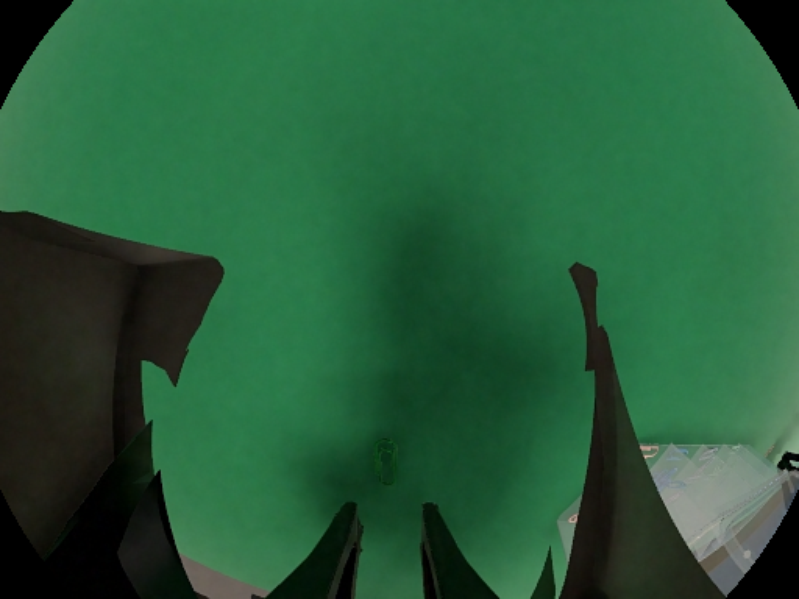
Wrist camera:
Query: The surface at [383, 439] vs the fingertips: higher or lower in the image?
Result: higher
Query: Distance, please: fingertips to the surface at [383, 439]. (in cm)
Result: 2.8 cm
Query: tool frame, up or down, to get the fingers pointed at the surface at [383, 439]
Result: up
